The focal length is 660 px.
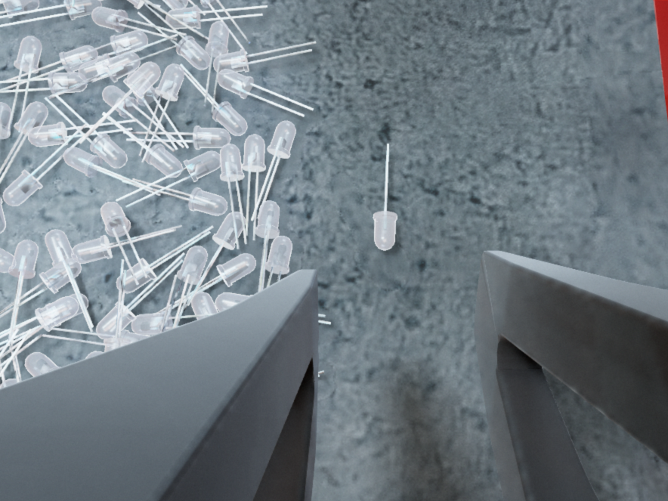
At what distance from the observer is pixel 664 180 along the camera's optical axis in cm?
15.8

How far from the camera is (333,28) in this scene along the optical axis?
17.6 cm

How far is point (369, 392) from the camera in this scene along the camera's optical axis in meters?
0.15

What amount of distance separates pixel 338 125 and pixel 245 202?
3.1cm

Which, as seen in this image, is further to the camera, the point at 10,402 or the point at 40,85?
the point at 40,85

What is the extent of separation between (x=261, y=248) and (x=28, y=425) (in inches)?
4.94

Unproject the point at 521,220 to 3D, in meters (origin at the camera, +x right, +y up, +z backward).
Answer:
(0.045, 0.007, -0.159)

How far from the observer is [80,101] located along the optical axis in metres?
0.17

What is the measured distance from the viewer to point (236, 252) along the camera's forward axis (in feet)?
0.52

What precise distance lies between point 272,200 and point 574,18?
0.301 ft

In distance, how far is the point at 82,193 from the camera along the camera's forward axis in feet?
0.54

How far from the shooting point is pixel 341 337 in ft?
0.50

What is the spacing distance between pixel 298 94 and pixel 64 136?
59mm

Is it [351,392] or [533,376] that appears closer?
[533,376]

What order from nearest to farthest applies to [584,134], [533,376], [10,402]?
1. [10,402]
2. [533,376]
3. [584,134]

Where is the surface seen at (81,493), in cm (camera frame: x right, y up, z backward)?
(-1.0, -1.0, -2.6)

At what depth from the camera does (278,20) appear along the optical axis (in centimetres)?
17.6
